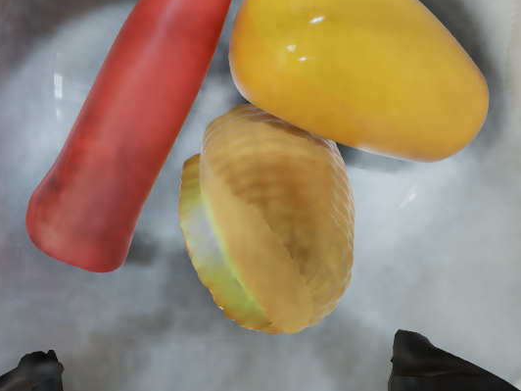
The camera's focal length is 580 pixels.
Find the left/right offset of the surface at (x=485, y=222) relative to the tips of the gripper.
5.4cm to the right
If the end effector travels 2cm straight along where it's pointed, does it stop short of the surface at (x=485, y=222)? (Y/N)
Y
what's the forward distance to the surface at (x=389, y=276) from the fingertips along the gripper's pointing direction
approx. 4.3cm
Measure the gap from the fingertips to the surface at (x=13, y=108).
approx. 7.3cm
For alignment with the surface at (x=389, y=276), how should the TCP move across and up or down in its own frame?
4.0cm to the right, then 1.5cm down
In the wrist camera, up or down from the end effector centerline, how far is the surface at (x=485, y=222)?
0.6cm up
